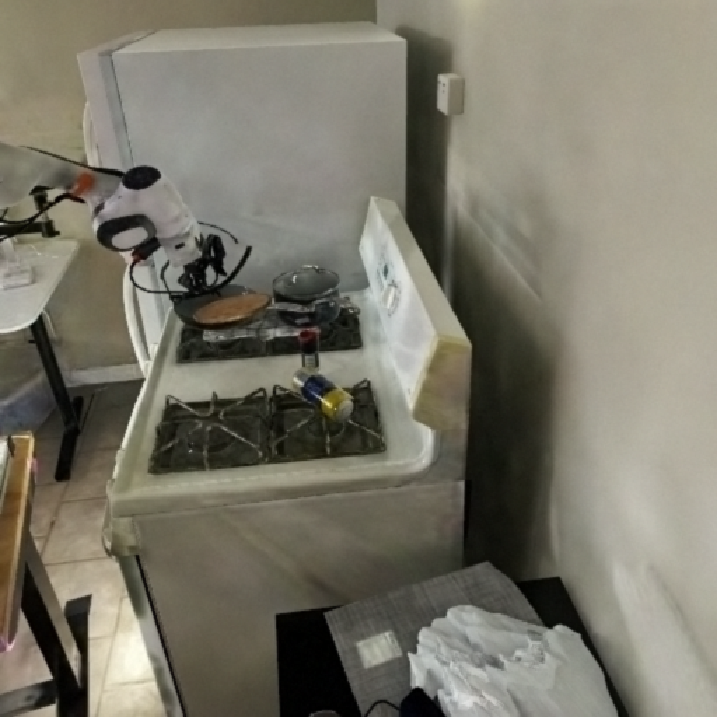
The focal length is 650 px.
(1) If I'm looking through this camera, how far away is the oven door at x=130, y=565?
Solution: ~119.4cm.
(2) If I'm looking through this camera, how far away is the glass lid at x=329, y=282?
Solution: ~154.7cm.
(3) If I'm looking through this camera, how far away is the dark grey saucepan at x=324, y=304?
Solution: ~151.9cm.
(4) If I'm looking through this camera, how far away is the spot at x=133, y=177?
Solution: ~121.3cm.
